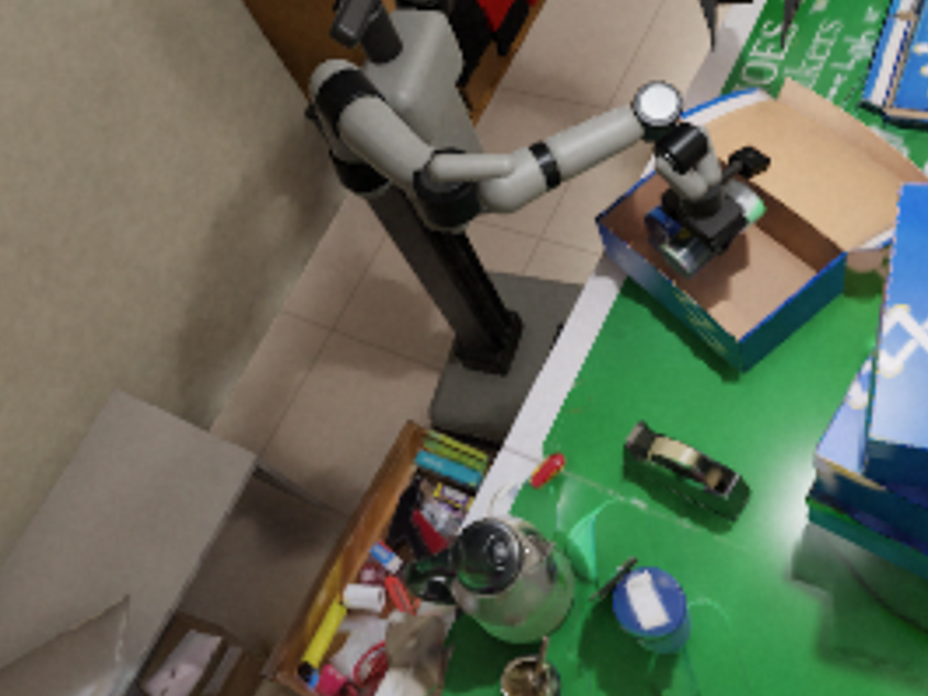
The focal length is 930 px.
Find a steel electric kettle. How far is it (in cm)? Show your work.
Position in the image: (527, 571)
Opposite edges: (473, 618), (522, 521)
Apparent span = √((522 - 473)² + (618 - 521)²) = 109 px
Actual span ≈ 14.1 cm
Depth = focal length × actual span / apparent span = 930 × 14.1 / 109 = 120.3 cm
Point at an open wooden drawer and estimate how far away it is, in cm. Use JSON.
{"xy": [288, 655], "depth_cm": 148.5}
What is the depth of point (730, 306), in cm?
144.7
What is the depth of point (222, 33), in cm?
244.8
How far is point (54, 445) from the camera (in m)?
2.396
